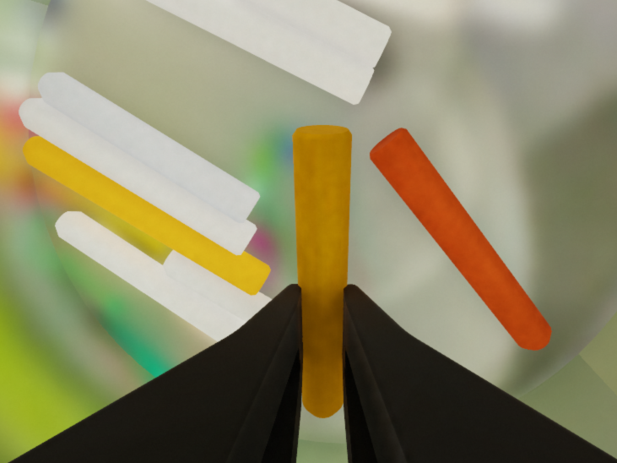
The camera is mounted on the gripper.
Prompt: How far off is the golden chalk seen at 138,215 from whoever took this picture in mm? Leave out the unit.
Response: 113

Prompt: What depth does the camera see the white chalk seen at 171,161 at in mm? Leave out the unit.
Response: 108

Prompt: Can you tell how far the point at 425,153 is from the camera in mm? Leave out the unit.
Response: 110

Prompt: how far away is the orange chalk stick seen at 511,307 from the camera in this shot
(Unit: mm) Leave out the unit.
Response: 112

